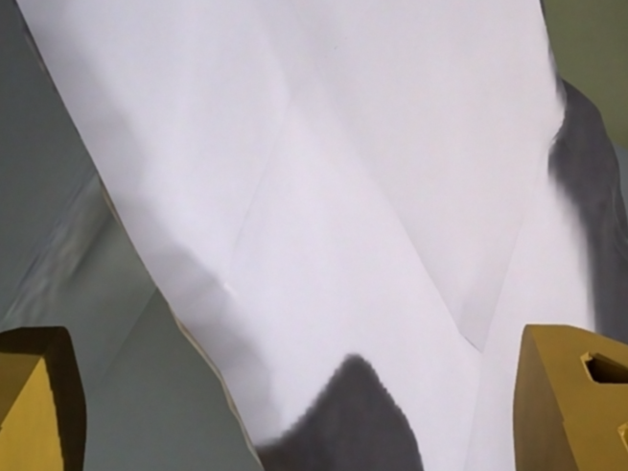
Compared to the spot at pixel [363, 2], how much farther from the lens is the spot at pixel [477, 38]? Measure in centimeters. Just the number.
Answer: 2.2
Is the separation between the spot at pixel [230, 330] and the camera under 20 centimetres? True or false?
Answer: True.
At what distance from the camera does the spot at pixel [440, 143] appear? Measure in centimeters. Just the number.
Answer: 12.8
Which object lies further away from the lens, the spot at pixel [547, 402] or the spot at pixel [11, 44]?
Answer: spot at pixel [11, 44]
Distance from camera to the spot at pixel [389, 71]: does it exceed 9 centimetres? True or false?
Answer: True.
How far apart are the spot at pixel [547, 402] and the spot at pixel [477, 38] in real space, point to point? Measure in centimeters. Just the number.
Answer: 6.0
